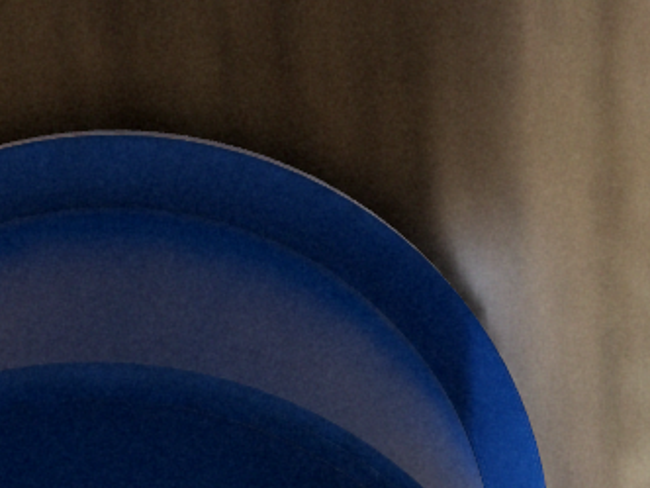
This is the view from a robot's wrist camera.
Weighing pixel (251,134) against pixel (149,275) for camera distance, the nearer is pixel (149,275).
The distance separating pixel (627,220) and pixel (149,275) is roughly 53 millimeters.
The estimated depth of pixel (335,361) from the camera is 111 millimeters.
Pixel (506,420) has a depth from the camera of 141 millimeters.
The camera is separated from pixel (557,392) by 149 millimeters.
